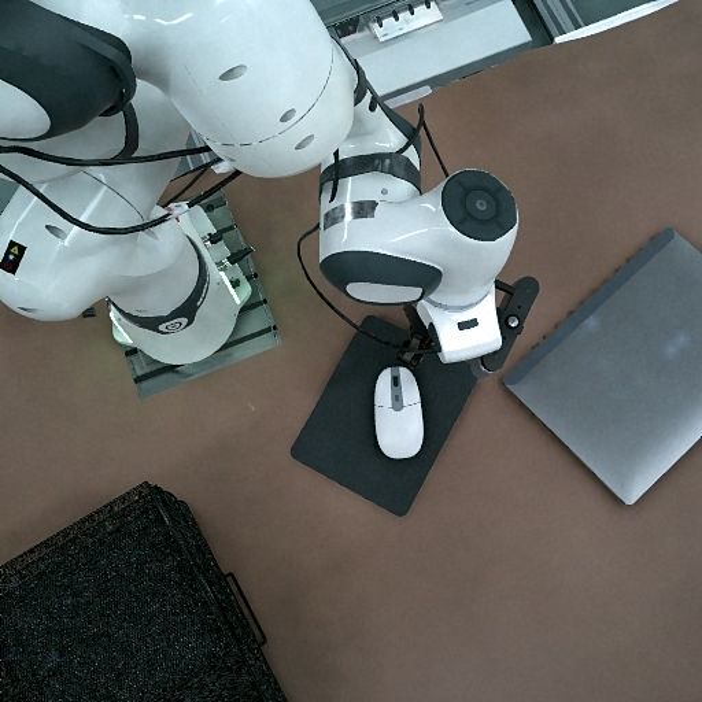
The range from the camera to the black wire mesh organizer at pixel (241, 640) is 34.8 inches.
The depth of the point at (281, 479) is 41.1 inches.
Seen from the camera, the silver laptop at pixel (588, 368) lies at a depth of 40.9 inches.
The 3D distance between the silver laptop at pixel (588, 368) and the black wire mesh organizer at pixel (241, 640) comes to 20.5 inches.
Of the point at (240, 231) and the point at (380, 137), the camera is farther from the point at (240, 231).
